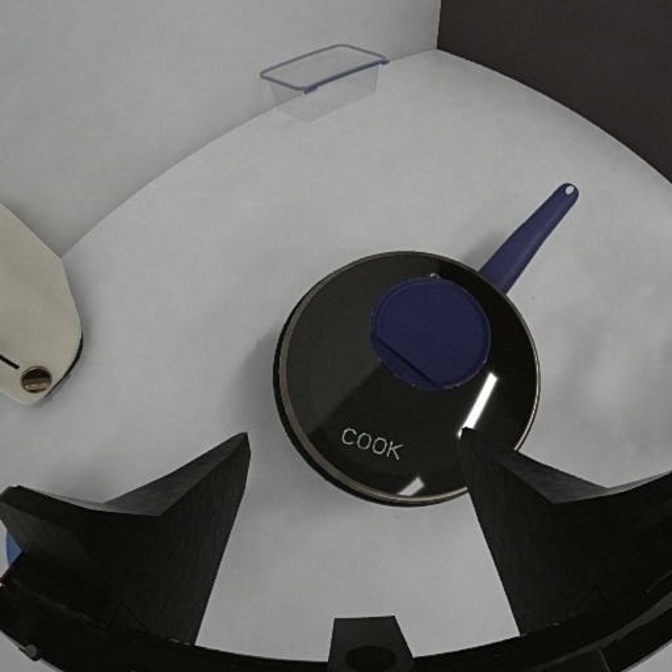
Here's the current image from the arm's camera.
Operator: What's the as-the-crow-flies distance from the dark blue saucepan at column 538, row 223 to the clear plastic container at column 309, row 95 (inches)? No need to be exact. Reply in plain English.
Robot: The Euclidean distance from the dark blue saucepan at column 538, row 223 to the clear plastic container at column 309, row 95 measures 14 inches.
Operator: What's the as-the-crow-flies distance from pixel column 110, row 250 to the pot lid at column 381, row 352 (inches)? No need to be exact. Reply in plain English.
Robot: The Euclidean distance from pixel column 110, row 250 to the pot lid at column 381, row 352 measures 16 inches.
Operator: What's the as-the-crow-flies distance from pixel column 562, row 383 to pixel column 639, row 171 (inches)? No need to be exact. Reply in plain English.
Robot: The Euclidean distance from pixel column 562, row 383 to pixel column 639, row 171 measures 21 inches.
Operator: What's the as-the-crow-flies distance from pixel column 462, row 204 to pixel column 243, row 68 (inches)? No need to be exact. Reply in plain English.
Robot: The Euclidean distance from pixel column 462, row 204 to pixel column 243, row 68 measures 15 inches.
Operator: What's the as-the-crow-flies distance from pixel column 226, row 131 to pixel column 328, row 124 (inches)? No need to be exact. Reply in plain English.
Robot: The Euclidean distance from pixel column 226, row 131 to pixel column 328, row 124 measures 6 inches.
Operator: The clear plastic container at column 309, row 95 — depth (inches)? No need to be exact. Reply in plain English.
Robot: The camera sees the clear plastic container at column 309, row 95 at a depth of 16 inches.
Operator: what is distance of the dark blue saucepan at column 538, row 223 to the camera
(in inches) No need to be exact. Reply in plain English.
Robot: The picture puts the dark blue saucepan at column 538, row 223 at a depth of 9 inches.
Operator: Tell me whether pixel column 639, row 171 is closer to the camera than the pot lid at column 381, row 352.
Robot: No
